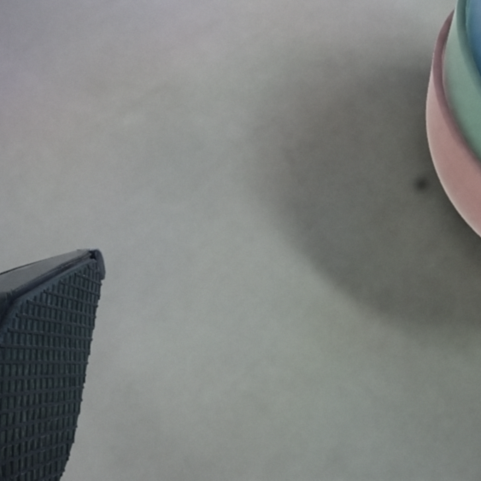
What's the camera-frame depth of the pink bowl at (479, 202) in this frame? Around 21.0 cm.
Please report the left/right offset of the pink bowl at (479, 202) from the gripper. 5.0 cm to the right.
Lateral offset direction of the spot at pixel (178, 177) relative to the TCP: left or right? Left.
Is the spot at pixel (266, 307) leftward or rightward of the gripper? Left.
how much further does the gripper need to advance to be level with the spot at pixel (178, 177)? Around 13.3 cm.
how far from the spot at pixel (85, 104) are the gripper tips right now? Around 18.8 cm.
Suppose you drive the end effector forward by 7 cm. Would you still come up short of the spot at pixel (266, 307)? Yes.
